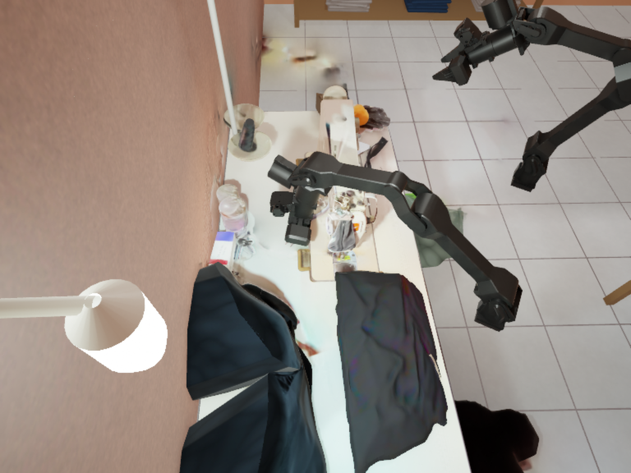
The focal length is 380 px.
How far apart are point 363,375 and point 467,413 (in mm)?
703

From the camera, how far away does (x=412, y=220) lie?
761mm

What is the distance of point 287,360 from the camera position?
711 mm

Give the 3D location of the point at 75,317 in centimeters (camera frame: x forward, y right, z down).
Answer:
(19.0, -11.9, 4.0)

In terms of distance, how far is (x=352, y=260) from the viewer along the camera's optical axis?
3.361 feet

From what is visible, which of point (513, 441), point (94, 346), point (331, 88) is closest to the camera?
point (94, 346)

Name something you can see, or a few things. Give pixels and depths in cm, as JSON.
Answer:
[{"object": "black fabric", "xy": [389, 304], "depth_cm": 92.6}, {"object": "grey pouch", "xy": [342, 235], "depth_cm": 85.6}]

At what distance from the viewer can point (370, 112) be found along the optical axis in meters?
1.37

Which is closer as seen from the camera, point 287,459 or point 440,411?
point 287,459

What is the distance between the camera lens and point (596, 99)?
94.1cm

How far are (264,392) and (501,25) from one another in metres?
0.95

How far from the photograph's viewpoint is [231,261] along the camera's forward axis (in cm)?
99.0

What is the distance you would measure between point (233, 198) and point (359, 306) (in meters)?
0.44

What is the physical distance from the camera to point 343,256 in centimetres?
99.5

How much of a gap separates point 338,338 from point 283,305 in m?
0.15

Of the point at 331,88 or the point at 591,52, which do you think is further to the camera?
the point at 331,88

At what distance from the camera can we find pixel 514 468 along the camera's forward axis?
4.264 feet

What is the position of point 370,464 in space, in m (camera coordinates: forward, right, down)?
(0.758, 0.109, 0.450)
